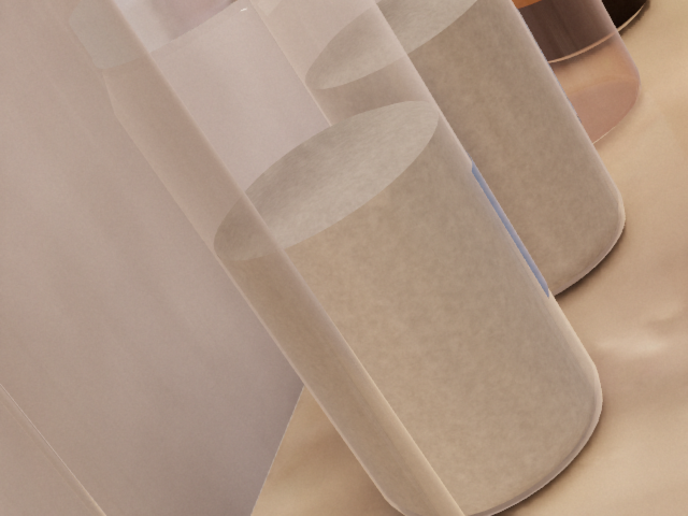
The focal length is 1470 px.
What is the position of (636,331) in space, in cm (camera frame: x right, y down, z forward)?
(7.7, 1.9, 38.6)

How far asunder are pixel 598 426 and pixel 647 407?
0.013 metres

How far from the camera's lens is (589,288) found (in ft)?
1.374

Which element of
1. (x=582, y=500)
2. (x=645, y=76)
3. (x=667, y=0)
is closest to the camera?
(x=582, y=500)

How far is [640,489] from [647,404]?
31 millimetres

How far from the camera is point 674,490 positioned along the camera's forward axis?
0.323 meters

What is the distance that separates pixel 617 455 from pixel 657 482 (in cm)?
1.8

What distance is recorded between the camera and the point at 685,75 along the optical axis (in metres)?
0.505

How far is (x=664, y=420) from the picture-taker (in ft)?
1.137

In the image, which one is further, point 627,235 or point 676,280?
point 627,235

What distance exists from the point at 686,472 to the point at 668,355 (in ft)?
0.160

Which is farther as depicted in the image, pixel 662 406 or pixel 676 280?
pixel 676 280

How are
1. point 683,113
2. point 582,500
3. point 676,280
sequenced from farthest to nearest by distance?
point 683,113
point 676,280
point 582,500

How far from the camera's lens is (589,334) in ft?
1.305

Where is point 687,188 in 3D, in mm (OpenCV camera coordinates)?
(102, -21, 436)

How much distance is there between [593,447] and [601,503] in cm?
2.2

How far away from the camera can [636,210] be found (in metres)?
0.443

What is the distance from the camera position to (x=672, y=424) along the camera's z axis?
344 mm

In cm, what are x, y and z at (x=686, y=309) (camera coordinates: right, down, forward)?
(8.9, 1.3, 38.2)

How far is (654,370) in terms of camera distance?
1.203ft

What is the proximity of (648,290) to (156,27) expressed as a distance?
0.546 feet

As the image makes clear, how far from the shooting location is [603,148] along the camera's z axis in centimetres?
49.3

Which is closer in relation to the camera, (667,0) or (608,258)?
(608,258)
